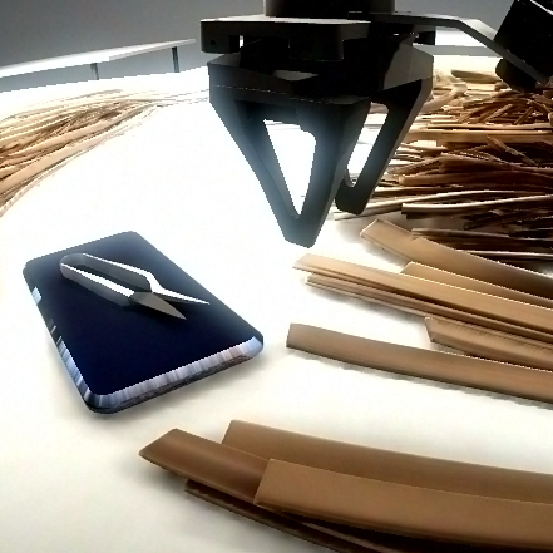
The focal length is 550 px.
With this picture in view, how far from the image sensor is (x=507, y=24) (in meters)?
0.17

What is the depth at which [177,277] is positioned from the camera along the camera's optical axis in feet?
0.96

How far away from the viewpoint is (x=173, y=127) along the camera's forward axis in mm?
723

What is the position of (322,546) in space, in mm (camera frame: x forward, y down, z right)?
(149, 79, 14)

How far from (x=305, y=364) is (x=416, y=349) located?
4.8 centimetres

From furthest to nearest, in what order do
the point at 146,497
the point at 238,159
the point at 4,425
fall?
the point at 238,159 > the point at 4,425 > the point at 146,497

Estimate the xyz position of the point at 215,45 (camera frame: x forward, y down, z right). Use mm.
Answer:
(201, -90, -23)

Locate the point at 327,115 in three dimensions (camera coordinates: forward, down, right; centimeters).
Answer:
(19.2, -5.7, 1.9)

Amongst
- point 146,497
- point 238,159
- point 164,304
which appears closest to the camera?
point 146,497

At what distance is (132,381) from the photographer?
0.694 ft

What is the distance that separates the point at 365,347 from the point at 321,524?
0.321 ft

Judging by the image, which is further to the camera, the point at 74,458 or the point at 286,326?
the point at 286,326

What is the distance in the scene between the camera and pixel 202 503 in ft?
0.55

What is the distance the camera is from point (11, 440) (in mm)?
194

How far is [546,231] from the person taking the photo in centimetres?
30.1

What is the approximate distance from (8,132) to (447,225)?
1.523ft

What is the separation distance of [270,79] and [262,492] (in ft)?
0.48

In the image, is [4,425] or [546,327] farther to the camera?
[546,327]

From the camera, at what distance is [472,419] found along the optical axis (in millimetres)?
195

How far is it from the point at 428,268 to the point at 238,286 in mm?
104

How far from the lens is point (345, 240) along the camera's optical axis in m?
0.35

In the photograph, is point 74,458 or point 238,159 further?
point 238,159

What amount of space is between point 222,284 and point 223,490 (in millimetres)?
154
